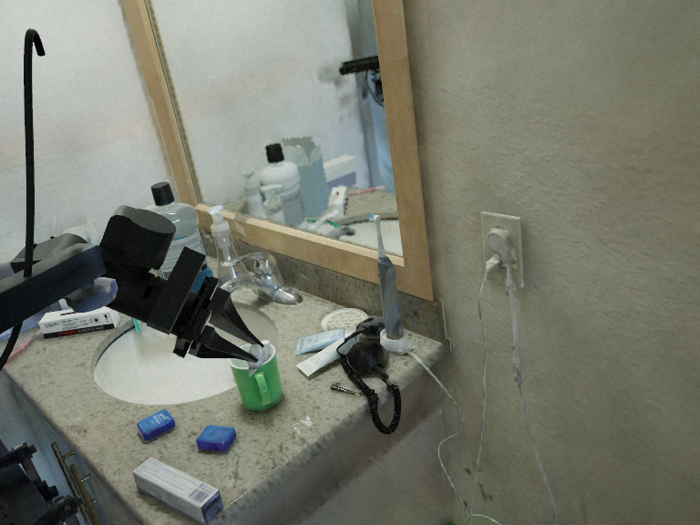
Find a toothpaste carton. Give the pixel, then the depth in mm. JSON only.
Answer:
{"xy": [193, 493], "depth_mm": 796}

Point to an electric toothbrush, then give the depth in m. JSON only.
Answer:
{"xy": [396, 325], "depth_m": 1.063}

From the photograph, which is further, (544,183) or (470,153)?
(470,153)

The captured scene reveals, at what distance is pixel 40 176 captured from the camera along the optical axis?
140.3cm

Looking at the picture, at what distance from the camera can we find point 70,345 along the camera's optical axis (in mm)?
1281

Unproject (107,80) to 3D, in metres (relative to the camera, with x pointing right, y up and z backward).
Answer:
(-0.584, 0.437, -1.462)

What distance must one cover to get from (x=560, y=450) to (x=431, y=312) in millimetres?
310

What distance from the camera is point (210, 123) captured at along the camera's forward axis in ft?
4.536

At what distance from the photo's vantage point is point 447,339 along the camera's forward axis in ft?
3.584

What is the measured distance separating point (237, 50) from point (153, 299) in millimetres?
681

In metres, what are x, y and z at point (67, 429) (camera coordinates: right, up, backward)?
(-0.471, -0.279, -1.015)

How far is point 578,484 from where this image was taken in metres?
1.009

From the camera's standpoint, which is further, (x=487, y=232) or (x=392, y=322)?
(x=392, y=322)

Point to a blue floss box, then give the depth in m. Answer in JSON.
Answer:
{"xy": [213, 443], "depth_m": 0.903}

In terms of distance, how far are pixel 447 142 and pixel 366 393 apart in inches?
16.27

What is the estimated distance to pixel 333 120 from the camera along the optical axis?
42.55 inches

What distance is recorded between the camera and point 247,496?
82.6cm

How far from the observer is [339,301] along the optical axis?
1261 millimetres

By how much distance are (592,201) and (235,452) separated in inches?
24.23

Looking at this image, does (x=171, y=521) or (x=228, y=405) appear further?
(x=228, y=405)
